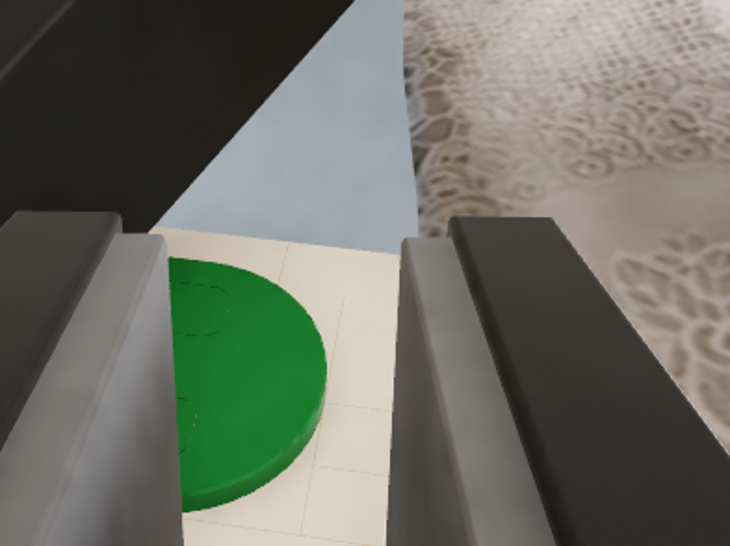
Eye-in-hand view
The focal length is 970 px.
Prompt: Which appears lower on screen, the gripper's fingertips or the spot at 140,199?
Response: The gripper's fingertips are lower in the photo.

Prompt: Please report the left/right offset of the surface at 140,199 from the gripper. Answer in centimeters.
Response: Close to 1.6cm to the left.

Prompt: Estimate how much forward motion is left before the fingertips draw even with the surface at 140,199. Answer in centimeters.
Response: It's 3.7cm.

